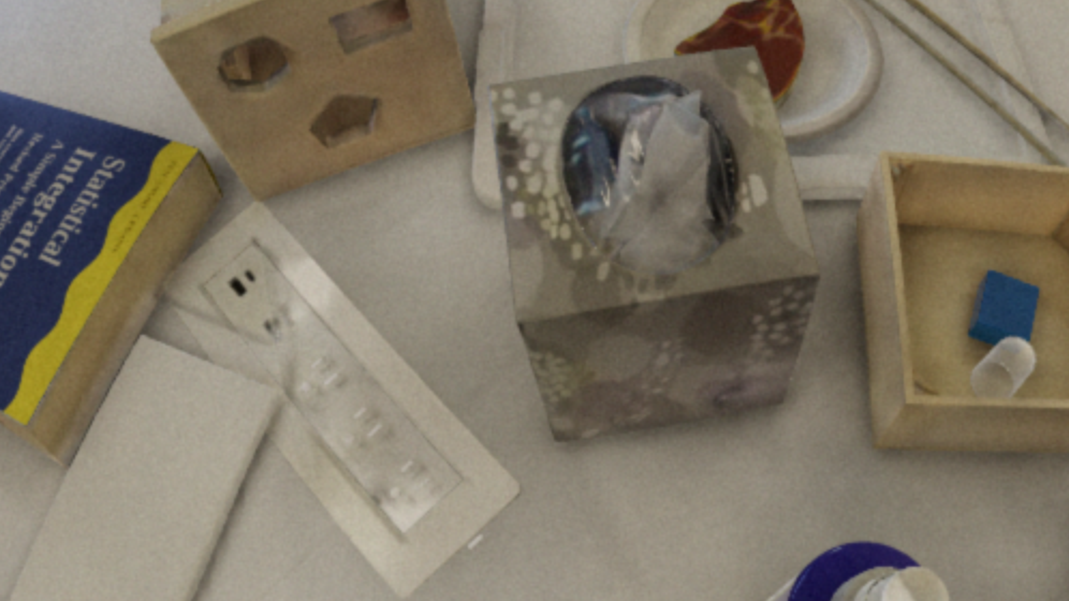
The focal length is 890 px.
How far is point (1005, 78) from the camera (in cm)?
49.2
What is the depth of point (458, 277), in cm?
45.4
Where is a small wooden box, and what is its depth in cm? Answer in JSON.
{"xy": [926, 353], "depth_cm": 43.5}
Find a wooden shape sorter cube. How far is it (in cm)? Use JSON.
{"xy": [329, 48], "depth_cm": 39.3}
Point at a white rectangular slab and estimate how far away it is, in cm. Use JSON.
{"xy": [166, 464], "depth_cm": 40.5}
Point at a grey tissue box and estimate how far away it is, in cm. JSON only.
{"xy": [655, 202], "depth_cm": 31.2}
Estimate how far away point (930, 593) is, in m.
0.210
